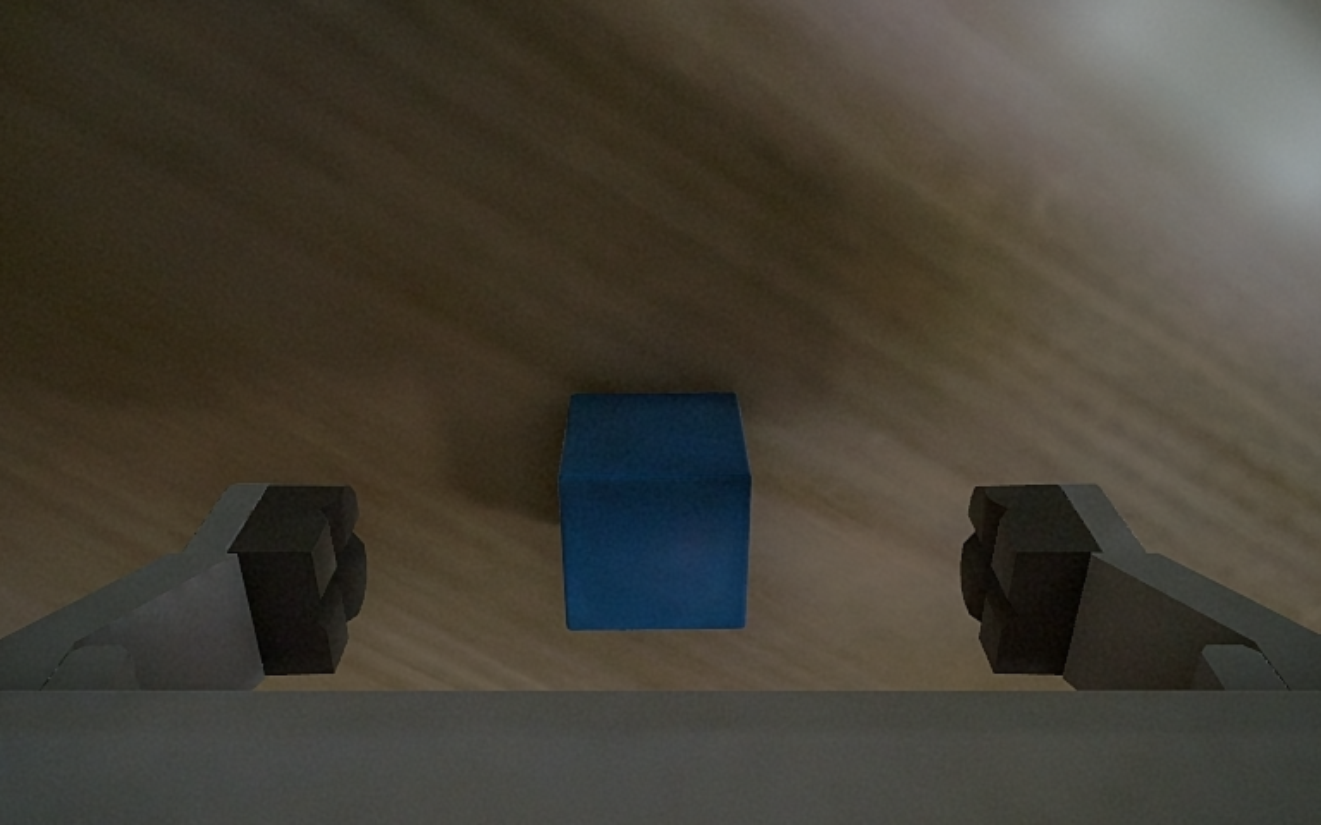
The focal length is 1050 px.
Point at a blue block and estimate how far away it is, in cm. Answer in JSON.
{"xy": [618, 478], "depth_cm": 13.8}
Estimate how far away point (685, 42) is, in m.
0.138
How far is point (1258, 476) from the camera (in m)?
0.170
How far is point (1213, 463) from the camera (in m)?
0.168
